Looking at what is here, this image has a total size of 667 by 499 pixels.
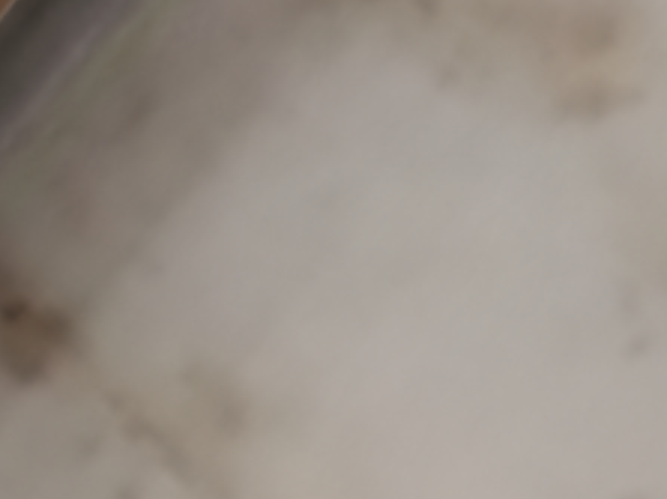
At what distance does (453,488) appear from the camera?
0.781ft

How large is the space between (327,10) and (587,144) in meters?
0.041

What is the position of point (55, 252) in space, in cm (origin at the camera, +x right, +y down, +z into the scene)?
(-3.9, 0.0, 24.2)

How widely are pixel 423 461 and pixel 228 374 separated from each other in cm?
3.0

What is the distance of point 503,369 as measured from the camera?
23.9 centimetres

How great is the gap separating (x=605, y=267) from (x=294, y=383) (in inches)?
1.84

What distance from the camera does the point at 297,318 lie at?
24.0cm

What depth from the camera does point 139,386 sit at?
0.790ft

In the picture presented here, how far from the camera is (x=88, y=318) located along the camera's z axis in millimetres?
242

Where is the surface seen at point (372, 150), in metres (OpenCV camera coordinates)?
(0.006, -0.014, 0.242)

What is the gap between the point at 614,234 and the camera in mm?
239

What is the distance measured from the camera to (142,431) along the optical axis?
0.788 ft

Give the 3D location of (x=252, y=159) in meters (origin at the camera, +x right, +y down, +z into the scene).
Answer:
(-0.011, -0.013, 0.242)

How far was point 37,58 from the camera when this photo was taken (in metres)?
0.245

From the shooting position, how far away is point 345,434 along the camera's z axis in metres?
0.239

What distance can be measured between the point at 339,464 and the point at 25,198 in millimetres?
58
